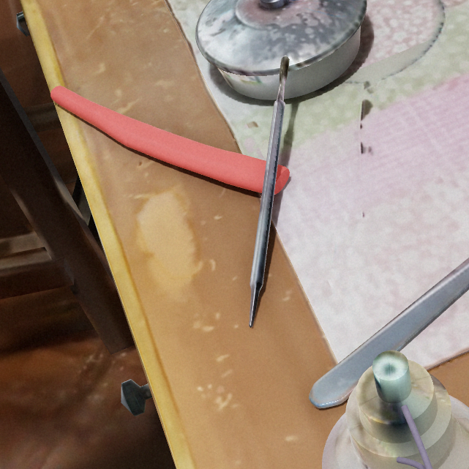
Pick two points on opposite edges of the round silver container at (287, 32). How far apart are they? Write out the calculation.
Actual span ≈ 8.7 cm
Edges: (195, 32), (359, 32)
Apparent span = 359 − 195 = 164 px
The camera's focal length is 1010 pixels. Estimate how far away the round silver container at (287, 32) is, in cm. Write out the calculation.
Depth = focal length × actual span ÷ apparent span = 1010 × 8.7 ÷ 164 = 53.6 cm
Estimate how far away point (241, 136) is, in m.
0.511
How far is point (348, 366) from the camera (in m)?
0.401
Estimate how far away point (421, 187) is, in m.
0.457
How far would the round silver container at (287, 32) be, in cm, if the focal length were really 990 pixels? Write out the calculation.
Depth = focal length × actual span ÷ apparent span = 990 × 8.7 ÷ 164 = 52.5 cm
